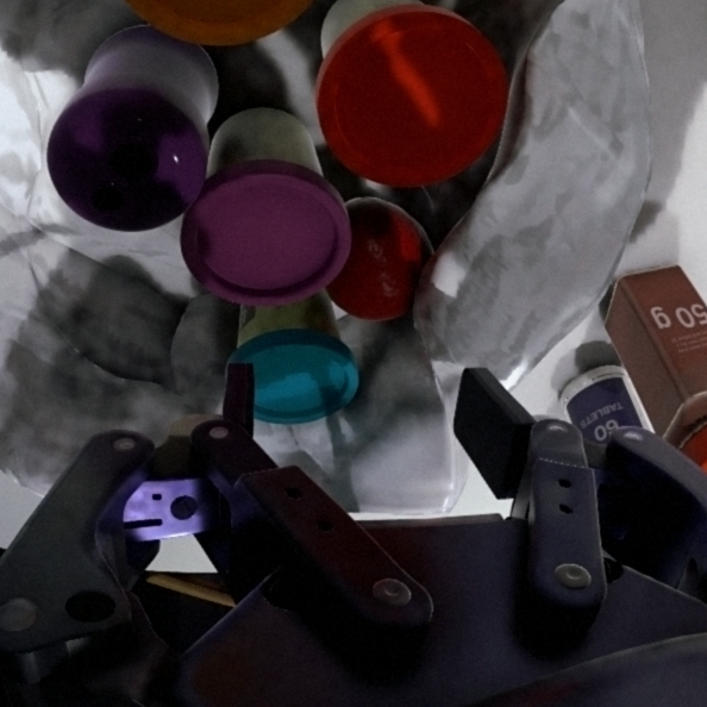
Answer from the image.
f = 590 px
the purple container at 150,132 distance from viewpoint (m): 0.129
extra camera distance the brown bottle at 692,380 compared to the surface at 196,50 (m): 0.072
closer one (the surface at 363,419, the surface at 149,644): surface at 149,644
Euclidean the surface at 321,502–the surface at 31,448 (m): 0.128
